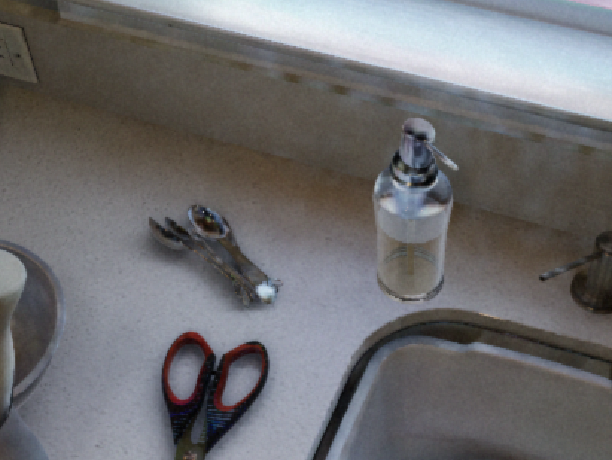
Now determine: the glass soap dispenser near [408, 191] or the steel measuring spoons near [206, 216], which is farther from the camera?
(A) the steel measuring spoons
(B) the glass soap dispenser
A
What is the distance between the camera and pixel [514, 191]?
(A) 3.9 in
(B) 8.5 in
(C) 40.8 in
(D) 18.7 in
C
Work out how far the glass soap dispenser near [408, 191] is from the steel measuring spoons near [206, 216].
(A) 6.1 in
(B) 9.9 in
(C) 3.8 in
B
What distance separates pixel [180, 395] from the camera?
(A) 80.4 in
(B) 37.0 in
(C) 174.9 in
B
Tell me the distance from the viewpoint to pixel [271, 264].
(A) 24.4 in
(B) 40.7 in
B
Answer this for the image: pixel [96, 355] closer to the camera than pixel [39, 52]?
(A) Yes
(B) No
A
